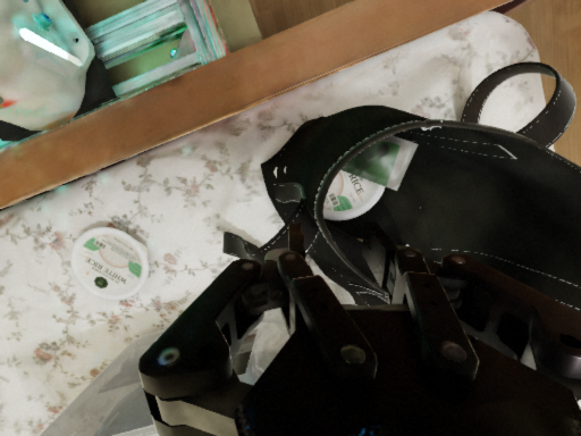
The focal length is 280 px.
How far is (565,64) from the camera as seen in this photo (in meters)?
1.17

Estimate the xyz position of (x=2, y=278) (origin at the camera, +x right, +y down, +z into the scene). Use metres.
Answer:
(-0.546, 0.115, 0.540)

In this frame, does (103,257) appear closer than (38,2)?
No

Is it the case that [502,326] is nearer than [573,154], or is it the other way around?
[502,326]

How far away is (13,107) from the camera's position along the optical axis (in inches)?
12.43

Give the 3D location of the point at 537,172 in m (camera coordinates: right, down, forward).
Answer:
(0.229, -0.043, 0.264)

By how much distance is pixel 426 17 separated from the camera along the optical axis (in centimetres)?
33.6

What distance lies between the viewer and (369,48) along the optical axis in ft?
1.13

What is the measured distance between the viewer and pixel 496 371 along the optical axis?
74 millimetres

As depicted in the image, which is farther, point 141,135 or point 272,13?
point 272,13

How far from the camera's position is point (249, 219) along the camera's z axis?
51.7 centimetres

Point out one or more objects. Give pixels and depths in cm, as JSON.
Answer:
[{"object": "white rice bowl", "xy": [107, 261], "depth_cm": 50.6}]

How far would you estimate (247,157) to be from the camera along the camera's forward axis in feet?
1.60

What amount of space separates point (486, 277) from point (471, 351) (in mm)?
48

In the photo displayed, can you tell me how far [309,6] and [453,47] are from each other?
89.8 cm

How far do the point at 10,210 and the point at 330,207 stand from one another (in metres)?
0.59

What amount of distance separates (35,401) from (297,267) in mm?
842

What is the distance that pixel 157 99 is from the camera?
14.14 inches
